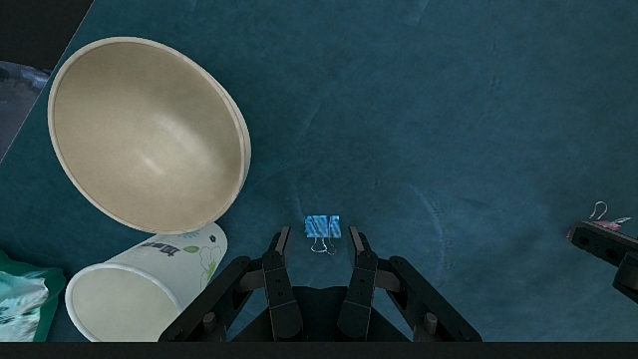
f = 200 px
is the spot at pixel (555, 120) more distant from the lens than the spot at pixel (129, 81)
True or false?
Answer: True
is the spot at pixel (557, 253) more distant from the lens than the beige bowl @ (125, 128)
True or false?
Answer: True
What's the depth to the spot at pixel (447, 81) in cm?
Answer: 15.8 cm
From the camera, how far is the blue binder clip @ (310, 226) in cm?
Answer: 18.7 cm
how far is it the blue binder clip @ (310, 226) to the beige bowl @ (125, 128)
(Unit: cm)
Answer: 16.4 cm
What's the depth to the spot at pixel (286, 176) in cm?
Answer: 18.2 cm
